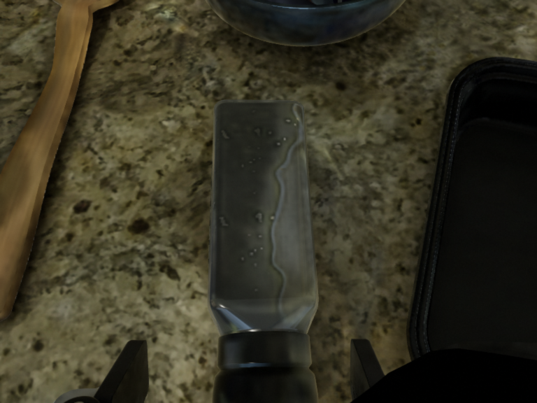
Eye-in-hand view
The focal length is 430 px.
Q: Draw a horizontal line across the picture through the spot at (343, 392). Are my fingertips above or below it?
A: Above
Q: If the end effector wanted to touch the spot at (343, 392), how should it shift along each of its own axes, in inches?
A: 1.9 in to the right, 2.3 in down, 2.2 in forward
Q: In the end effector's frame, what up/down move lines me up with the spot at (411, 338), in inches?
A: 0.5 in down
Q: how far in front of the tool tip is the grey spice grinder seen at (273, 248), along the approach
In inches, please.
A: Approximately 1.8 in
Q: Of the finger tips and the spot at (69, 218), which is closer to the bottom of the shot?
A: The finger tips
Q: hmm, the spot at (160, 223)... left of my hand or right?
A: Left
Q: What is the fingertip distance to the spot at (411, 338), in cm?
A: Approximately 8.4 cm
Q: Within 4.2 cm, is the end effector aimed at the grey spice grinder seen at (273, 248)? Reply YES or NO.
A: YES
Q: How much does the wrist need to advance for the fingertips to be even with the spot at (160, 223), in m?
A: Approximately 0.111 m
